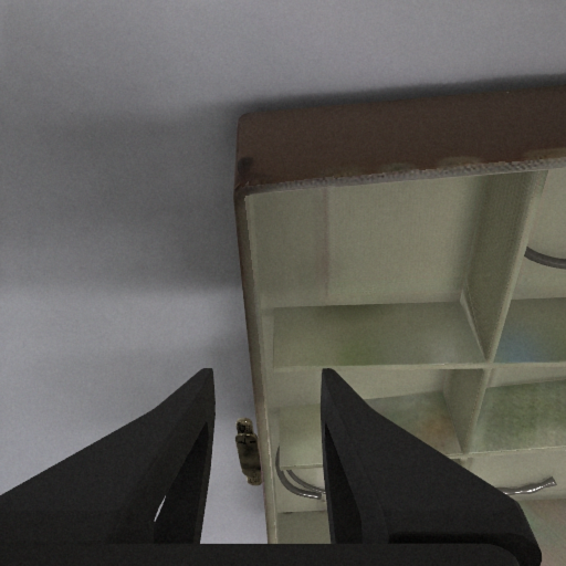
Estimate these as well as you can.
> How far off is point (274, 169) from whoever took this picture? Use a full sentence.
The distance between the camera and point (274, 169) comes out to 145 mm.
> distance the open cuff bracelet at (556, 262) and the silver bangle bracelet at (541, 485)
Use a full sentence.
The silver bangle bracelet at (541, 485) lies at a distance from the open cuff bracelet at (556, 262) of about 147 mm.
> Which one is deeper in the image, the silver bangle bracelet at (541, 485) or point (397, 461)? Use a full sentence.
For point (397, 461) versus the silver bangle bracelet at (541, 485), the deeper object is the silver bangle bracelet at (541, 485).
